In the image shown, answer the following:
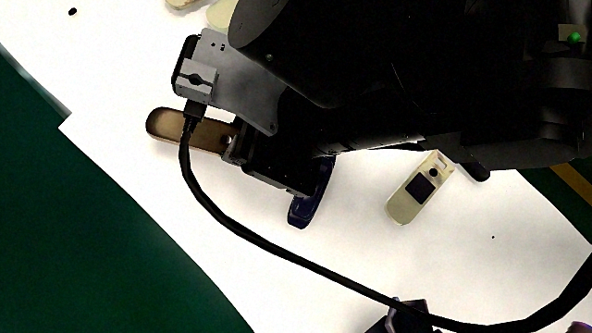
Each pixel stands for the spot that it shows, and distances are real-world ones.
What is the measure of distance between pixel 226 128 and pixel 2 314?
25.6 centimetres

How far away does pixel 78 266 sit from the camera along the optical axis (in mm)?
318

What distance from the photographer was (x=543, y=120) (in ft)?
0.41

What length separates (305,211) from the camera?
1.141 feet

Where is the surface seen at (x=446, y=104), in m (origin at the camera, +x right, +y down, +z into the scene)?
(0.072, -0.030, 0.163)

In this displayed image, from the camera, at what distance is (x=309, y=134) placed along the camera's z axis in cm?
22.5

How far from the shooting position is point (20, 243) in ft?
1.03

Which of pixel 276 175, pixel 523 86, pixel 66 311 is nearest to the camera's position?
pixel 523 86

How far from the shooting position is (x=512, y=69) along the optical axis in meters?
0.13

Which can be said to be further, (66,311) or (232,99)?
(66,311)

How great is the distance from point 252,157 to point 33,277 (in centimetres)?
24.7

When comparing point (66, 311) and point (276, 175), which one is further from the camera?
point (66, 311)

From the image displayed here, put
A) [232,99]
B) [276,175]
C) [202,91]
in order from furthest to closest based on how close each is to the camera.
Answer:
[276,175]
[232,99]
[202,91]

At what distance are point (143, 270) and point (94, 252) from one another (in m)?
0.05

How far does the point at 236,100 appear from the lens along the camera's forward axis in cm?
22.3

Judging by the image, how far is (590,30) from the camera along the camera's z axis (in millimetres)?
122

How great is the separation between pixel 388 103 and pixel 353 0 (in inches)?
2.69

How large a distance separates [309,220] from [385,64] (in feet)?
0.75

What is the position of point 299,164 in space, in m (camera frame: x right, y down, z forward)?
(0.003, -0.002, 0.264)

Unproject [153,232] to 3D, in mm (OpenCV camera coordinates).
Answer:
(-142, 66, 337)

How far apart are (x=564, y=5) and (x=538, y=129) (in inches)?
1.88

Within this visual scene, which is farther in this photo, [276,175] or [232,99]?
[276,175]

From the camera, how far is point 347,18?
0.13 m
